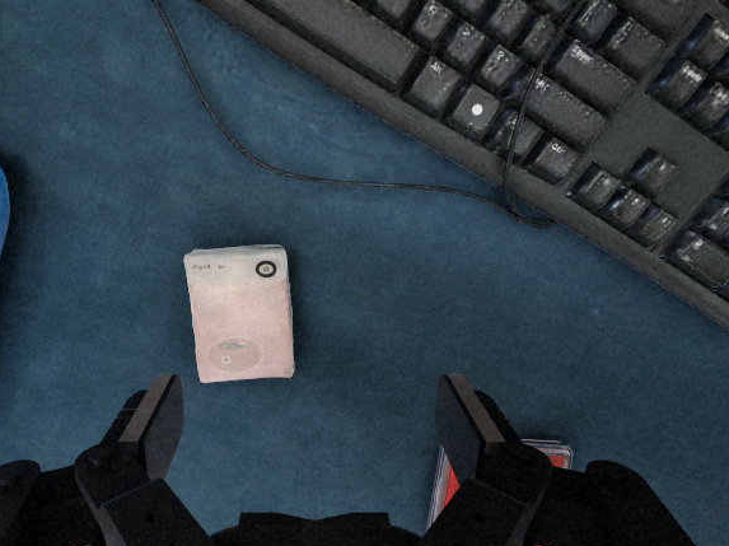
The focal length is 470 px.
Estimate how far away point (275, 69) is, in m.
0.239
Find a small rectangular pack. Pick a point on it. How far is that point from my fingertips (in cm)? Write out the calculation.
Where the fingertips would meet: pixel (309, 389), depth ≈ 16.5 cm
Small rectangular pack: pixel (236, 306), depth ≈ 25.0 cm
Ahead = object depth - fingertip depth = 25.0 - 16.5 = 8.5 cm
Right of the fingertips ≈ -3.8 cm
Down from the fingertips ≈ -2.3 cm
Distance = √(ahead² + right² + down²) = √(8.5² + (-3.8)² + (-2.3)²) = 9.6 cm
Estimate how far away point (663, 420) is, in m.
0.300
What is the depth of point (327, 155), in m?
0.252
